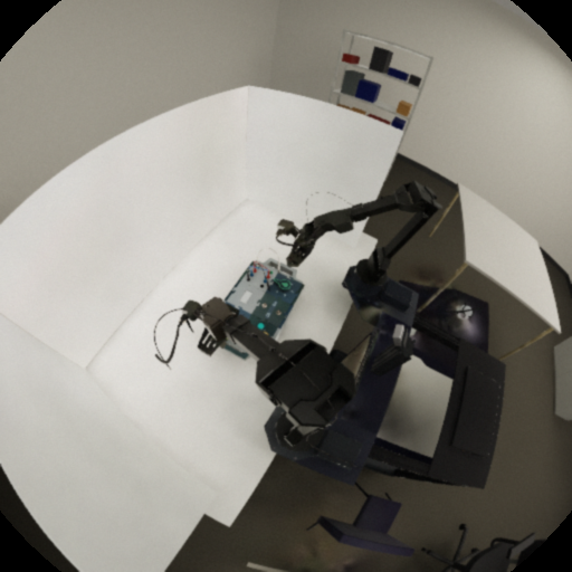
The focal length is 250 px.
**How far does the spot at pixel (363, 240) lie from the point of view of this shot, in millimeters?**
Approx. 1205 millimetres

**What depth would a depth sensor at the camera report for the spot at pixel (135, 373), in millimeters?**
Approx. 732 millimetres

**What is the distance between the camera and the spot at pixel (126, 336), in millimeters?**
Approx. 798 millimetres

**If I'm looking through this camera, how far away is the spot at pixel (161, 283), in millimeters?**
Approx. 942 millimetres

**Does the spot at pixel (337, 312) appear deeper in the image than the spot at pixel (213, 480)?**
Yes

